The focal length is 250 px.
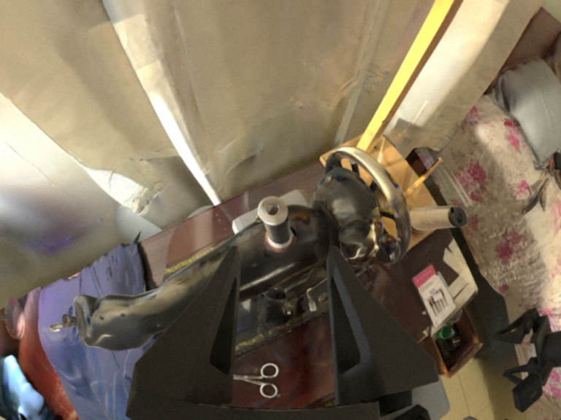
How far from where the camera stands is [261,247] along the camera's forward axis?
0.677ft

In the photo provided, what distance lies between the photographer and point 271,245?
0.669 feet

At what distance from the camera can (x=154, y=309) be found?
0.655 ft

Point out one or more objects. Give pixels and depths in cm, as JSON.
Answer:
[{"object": "dark grey thread spool", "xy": [275, 217], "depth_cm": 14.7}, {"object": "small silver scissors", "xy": [249, 378], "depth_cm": 31.4}, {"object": "grey pillow", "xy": [529, 104], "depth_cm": 49.4}]

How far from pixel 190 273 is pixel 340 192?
0.498 feet

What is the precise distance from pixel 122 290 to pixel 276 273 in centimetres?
32.0

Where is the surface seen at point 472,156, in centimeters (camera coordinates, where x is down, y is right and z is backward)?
(-18.5, 66.3, -66.1)

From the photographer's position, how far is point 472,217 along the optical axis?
74.8 cm

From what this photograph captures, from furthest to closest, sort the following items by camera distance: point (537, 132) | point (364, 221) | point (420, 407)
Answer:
point (420, 407) > point (537, 132) > point (364, 221)

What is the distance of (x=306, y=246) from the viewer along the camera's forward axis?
0.213 m

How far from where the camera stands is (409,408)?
0.705 meters

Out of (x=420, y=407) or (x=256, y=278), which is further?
(x=420, y=407)

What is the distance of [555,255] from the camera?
432 mm

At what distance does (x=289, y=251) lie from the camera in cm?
21.0

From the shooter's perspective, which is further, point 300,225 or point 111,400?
point 111,400

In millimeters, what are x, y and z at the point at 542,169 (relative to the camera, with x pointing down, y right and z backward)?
(-150, 966, -537)

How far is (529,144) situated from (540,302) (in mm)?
579

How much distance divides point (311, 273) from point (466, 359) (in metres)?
0.457
